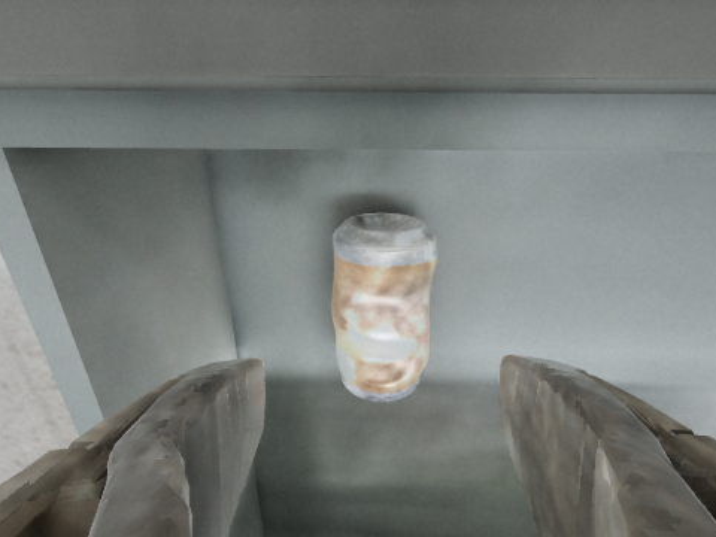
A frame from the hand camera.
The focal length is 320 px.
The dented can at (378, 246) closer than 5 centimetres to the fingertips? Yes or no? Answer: No
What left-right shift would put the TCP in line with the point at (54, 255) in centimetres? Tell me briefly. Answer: Just about 10.6 centimetres left.
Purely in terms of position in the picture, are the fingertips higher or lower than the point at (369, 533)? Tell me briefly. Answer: In the picture, the fingertips appear higher than the point at (369, 533).
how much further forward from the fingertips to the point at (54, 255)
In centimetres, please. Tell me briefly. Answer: 1.6 centimetres.
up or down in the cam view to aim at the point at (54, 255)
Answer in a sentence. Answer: Camera frame says up.
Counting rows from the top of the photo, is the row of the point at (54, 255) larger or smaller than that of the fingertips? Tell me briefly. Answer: The row number is smaller for the point at (54, 255).
